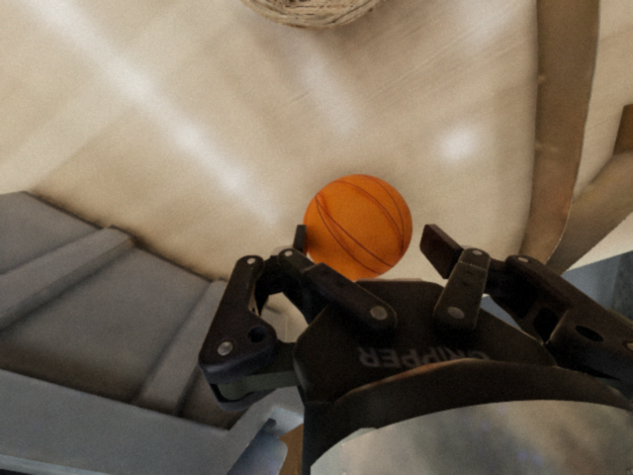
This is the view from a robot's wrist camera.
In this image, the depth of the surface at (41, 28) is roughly 150 mm.
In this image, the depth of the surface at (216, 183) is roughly 202 mm.
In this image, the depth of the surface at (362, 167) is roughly 193 mm.
